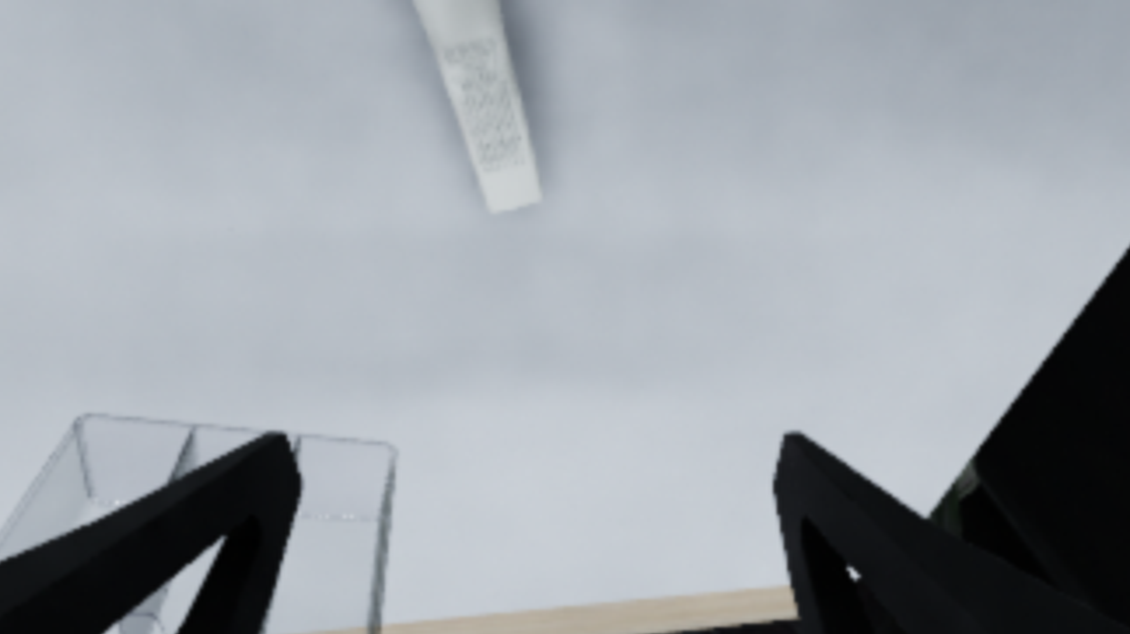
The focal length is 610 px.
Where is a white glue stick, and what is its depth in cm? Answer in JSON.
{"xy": [502, 117], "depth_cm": 18.3}
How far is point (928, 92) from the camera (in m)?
0.220
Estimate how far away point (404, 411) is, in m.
0.278
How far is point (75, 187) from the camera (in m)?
0.196
